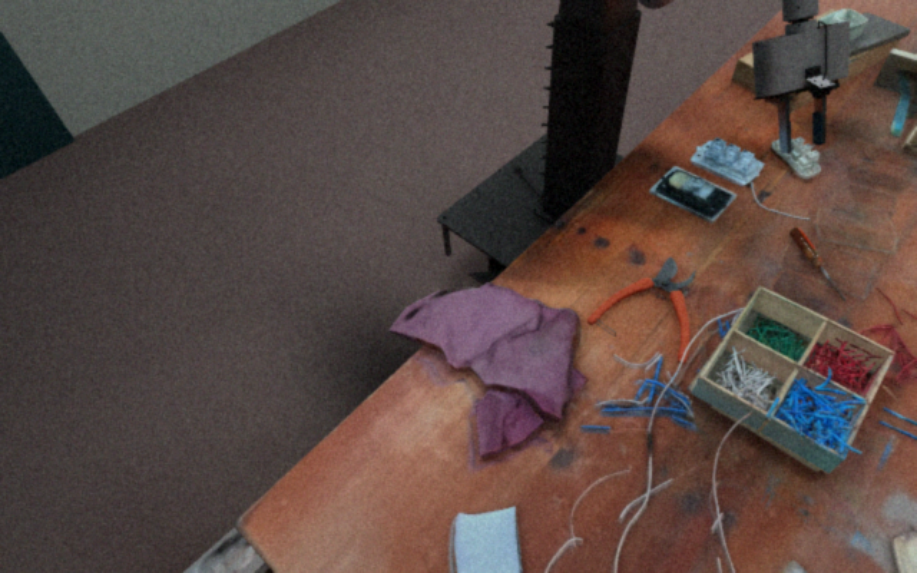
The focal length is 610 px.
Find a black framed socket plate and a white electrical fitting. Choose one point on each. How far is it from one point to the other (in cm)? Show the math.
Black framed socket plate: pixel (689, 192), depth ~ 104.4 cm
White electrical fitting: pixel (717, 153), depth ~ 109.1 cm
Gap in the image plane ~ 10.1 cm
Depth gap = 109.1 - 104.4 = 4.7 cm
Straight-line distance = sqrt(gap in the image plane**2 + depth gap**2) = sqrt(10.1**2 + 4.7**2) = 11.1 cm
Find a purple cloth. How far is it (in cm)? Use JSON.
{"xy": [500, 331], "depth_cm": 86.9}
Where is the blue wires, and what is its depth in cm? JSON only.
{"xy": [805, 394], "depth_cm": 77.5}
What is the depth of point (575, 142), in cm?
149.1
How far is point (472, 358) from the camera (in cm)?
86.4
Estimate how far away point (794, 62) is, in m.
0.997
